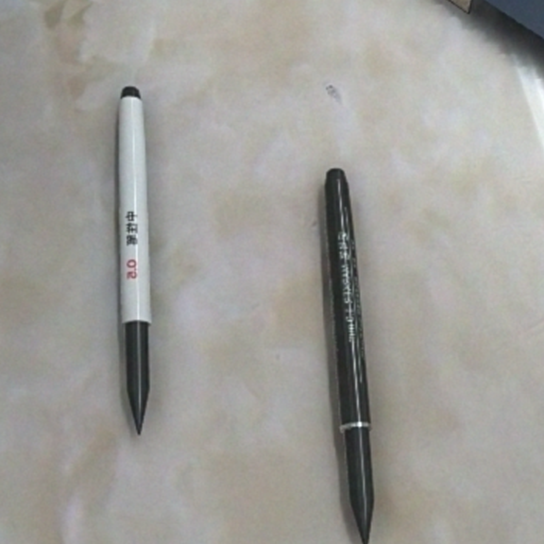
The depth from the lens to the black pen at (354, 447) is 27 cm.
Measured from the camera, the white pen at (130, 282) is 30 cm away.
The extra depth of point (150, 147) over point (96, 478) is 5 cm.
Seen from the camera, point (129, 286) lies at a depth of 30 cm.
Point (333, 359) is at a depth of 30 cm.
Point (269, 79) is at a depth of 34 cm.
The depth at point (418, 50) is 34 cm.
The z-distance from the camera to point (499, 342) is 29 cm.
